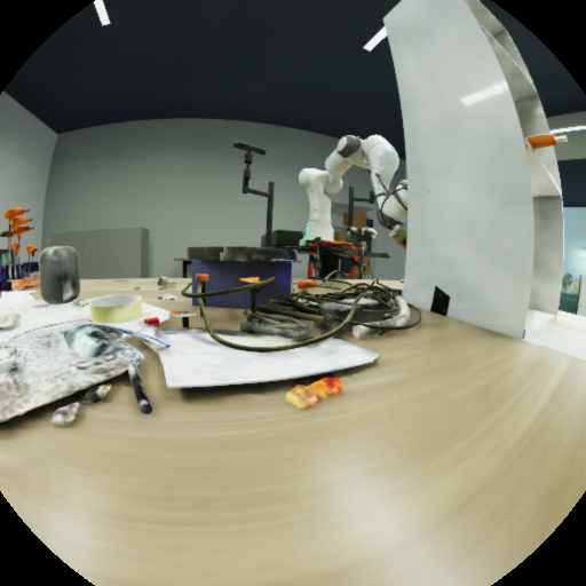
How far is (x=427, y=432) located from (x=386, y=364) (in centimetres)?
9.6

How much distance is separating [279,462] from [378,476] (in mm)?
45

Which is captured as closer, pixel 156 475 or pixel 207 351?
pixel 156 475

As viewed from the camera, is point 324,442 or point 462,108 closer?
point 324,442

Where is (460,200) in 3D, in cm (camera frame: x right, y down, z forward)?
(30.0, -16.5, 34.3)

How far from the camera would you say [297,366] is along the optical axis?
0.179 m

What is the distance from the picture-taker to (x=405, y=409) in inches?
5.23

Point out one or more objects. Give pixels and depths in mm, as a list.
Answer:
- white sheet (205, 355): 186 mm
- yellow tape roll (111, 314): 255 mm
- small loudspeaker (53, 276): 289 mm
- clear plastic bag (33, 363): 102 mm
- small cable hank (280, 327): 254 mm

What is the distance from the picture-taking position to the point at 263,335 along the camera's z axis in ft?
0.846

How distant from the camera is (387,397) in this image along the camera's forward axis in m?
0.148

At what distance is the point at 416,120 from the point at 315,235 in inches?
31.64

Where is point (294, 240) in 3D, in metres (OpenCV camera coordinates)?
(0.010, -0.306, 1.411)

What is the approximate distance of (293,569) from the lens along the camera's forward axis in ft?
0.131

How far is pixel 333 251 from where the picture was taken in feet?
3.466

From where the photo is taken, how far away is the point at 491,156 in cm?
26.0

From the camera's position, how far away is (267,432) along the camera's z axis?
114mm

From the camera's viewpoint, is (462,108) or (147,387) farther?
(462,108)
